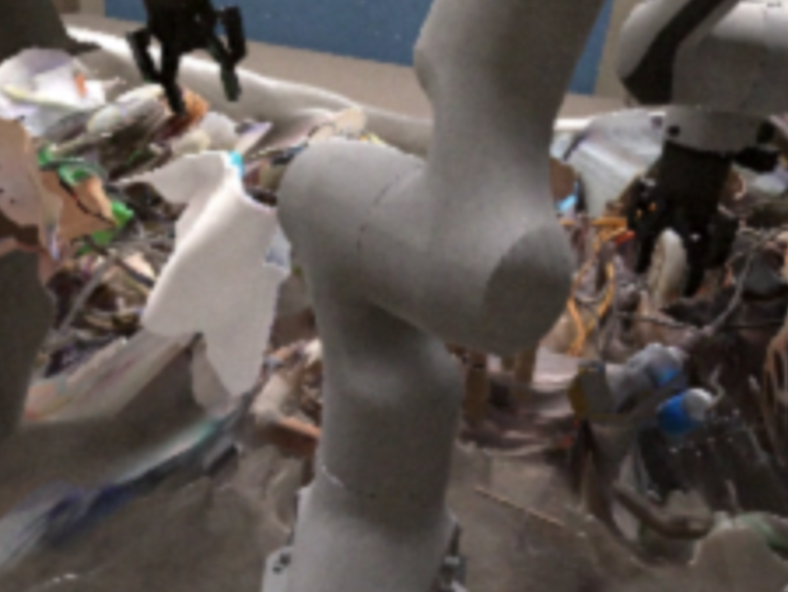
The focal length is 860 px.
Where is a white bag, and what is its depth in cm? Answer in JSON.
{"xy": [215, 246], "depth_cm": 83.6}
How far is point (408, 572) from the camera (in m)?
0.669
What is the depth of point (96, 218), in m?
0.936
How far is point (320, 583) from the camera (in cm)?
66.0
